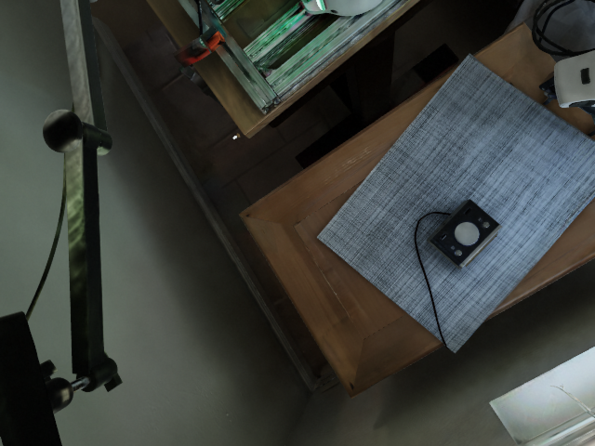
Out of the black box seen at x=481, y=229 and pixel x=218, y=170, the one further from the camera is pixel x=218, y=170.
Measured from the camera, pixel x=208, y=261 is 125.6 cm away.
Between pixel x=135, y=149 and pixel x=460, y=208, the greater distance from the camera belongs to pixel x=135, y=149.
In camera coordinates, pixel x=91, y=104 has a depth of 42.3 cm.
